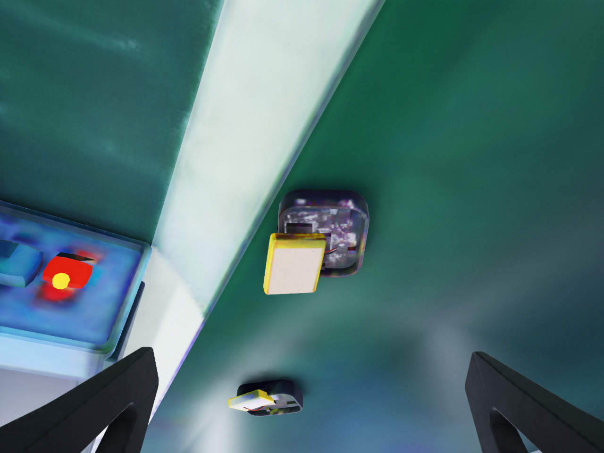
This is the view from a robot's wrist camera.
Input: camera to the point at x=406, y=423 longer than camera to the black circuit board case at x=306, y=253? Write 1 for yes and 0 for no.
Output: 1
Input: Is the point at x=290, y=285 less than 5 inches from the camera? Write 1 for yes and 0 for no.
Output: 0
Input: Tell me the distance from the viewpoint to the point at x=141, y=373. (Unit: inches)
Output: That's 4.0 inches.
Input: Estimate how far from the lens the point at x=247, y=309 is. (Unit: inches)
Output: Around 9.9 inches.
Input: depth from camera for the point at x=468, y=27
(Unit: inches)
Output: I'd say 5.2 inches.
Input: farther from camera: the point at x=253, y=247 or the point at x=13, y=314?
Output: The point at x=253, y=247 is further.
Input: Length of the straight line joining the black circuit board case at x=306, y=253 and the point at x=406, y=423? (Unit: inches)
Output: About 11.4 inches, straight-line.
